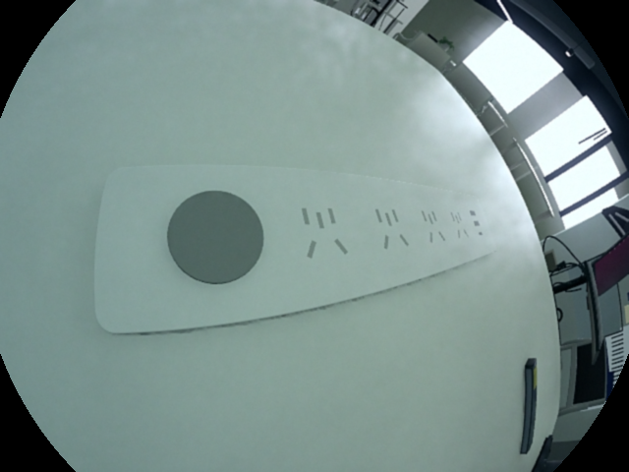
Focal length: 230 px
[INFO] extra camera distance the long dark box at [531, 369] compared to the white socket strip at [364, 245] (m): 0.04
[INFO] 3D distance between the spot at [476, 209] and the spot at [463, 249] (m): 0.07
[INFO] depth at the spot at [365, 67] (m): 0.21
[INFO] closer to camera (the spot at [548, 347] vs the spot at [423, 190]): spot at [423, 190]
